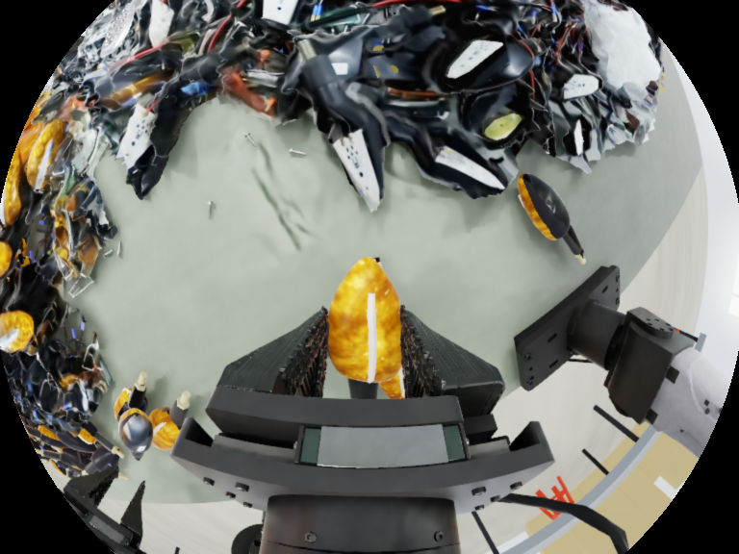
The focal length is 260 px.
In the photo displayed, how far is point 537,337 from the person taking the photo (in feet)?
0.715

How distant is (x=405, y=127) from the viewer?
0.164 metres

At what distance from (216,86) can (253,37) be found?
5.2 centimetres

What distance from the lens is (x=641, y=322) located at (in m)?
0.133

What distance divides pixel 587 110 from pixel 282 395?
42.0 cm

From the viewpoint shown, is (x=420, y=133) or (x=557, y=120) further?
(x=557, y=120)

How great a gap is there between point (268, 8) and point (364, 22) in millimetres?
81

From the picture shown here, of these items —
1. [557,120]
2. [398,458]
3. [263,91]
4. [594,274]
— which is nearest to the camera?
[398,458]

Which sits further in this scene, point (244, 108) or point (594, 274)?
point (594, 274)

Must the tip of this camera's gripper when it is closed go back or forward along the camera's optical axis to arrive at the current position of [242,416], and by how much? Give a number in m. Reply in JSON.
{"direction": "back", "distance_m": 0.088}

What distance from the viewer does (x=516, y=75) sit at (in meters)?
0.124

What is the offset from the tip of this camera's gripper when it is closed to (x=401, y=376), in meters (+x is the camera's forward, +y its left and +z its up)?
(0.041, -0.027, -0.052)

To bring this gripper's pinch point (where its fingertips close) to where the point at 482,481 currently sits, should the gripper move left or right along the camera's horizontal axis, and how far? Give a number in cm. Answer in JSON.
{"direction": "right", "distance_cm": 2.8}

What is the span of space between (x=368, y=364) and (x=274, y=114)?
0.183 metres

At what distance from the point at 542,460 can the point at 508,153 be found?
0.239 m

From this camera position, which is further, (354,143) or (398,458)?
(354,143)

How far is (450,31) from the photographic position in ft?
0.432

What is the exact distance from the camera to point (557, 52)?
0.153 metres

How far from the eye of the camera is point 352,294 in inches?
4.93

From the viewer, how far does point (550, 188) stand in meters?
0.177

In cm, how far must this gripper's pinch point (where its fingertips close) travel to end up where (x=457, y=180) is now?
12.1

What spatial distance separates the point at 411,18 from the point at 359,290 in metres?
0.196

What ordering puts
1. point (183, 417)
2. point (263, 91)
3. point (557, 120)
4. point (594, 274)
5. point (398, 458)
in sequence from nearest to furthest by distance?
point (398, 458) → point (263, 91) → point (183, 417) → point (557, 120) → point (594, 274)

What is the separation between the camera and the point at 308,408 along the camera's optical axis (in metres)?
0.059

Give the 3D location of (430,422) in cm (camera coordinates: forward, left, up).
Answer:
(5.5, -1.5, -3.5)

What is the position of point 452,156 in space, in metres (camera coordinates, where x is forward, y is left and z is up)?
(0.182, -0.066, 0.095)

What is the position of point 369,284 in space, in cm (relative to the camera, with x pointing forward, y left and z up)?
(12.5, 0.0, -0.3)
